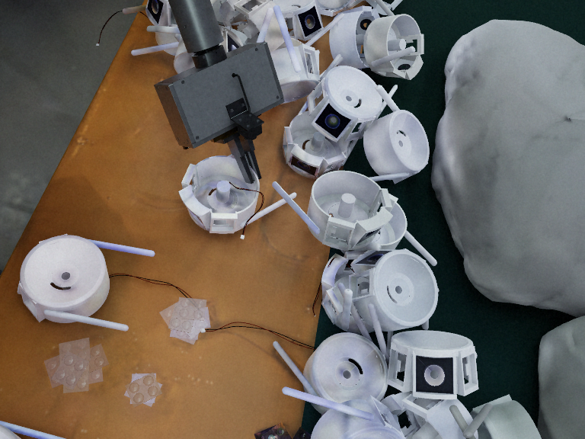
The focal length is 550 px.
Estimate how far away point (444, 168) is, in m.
0.85
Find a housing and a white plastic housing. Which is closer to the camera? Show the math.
Housing: pixel (349, 207), depth ≈ 70.8 cm
White plastic housing: pixel (226, 174), depth ≈ 80.3 cm
Comparison: 70.8 < 80.3
Closer: housing
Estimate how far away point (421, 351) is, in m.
0.63
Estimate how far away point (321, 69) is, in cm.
99.7
